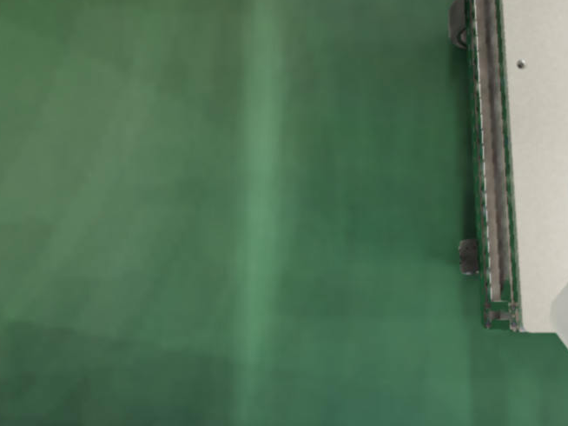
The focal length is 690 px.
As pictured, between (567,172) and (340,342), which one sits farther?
(340,342)

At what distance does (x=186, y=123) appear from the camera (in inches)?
41.26

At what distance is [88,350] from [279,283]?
294 mm

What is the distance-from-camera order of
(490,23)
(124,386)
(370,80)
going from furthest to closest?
1. (370,80)
2. (124,386)
3. (490,23)

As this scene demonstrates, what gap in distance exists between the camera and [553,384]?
1.00 m

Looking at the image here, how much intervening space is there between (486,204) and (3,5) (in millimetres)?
803

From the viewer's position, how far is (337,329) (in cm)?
100.7

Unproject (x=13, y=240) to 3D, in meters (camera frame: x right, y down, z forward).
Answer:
(-0.404, 0.041, 1.022)

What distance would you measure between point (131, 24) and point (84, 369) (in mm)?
529

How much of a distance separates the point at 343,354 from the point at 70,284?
0.41 m

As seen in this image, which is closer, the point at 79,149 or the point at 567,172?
the point at 567,172

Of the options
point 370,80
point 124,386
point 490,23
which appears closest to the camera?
point 490,23

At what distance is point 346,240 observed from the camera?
1.02m

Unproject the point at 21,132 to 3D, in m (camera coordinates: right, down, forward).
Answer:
(-0.403, -0.123, 1.045)

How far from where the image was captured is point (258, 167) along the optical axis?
1039 mm

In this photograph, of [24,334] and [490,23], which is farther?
[24,334]

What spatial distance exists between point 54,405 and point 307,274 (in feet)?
1.34

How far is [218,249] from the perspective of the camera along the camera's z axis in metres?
1.02

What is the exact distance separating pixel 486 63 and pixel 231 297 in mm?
486

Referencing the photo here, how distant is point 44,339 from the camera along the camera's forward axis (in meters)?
1.00

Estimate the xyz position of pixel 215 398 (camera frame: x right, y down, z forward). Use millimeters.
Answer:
(-98, 266, 993)

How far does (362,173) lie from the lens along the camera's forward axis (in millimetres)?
1039

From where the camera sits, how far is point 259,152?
1042 mm
